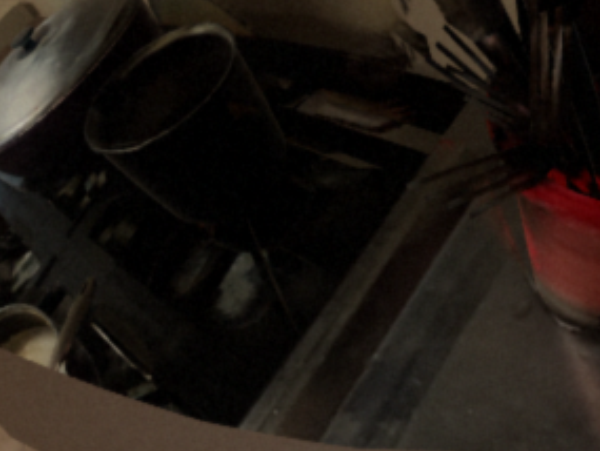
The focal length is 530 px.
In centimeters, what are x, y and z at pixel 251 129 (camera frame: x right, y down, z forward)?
(-4.0, -7.8, 43.0)

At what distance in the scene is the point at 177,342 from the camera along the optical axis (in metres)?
0.45

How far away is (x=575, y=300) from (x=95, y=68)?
0.55 meters

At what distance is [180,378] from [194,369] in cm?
1.6

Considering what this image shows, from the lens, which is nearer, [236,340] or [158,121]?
[158,121]

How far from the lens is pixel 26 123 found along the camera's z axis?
55.9 cm

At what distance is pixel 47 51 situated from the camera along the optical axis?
0.61m

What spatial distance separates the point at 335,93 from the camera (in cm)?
56.3

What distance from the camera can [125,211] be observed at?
619 mm

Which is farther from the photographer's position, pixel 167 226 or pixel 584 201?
pixel 167 226

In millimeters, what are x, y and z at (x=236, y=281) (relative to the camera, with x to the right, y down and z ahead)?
(-73, 63, 606)

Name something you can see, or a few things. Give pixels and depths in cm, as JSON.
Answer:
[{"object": "red utensil tub", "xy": [594, 258], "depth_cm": 16.7}, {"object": "small dark pot", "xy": [192, 81], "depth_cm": 51.2}]

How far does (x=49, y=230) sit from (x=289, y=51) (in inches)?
14.69

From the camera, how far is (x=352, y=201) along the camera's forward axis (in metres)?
0.60

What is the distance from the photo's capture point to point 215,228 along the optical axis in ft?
1.74

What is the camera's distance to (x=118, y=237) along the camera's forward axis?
73.4 cm

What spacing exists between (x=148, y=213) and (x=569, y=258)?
25.10 inches

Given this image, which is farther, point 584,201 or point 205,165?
point 205,165
